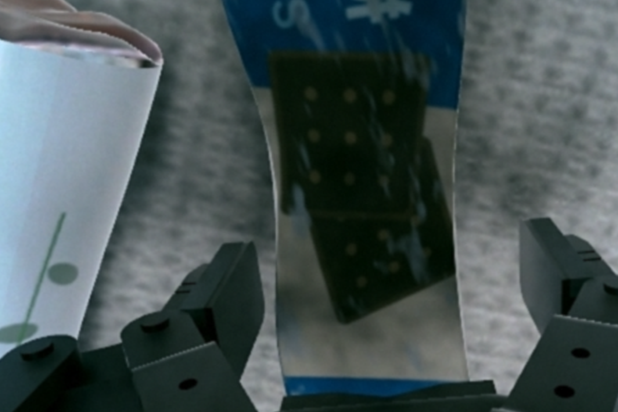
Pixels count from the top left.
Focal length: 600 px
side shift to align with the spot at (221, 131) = left 0.046 m
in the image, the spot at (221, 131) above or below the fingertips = above
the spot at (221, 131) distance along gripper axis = 0.026 m
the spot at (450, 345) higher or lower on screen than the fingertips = lower
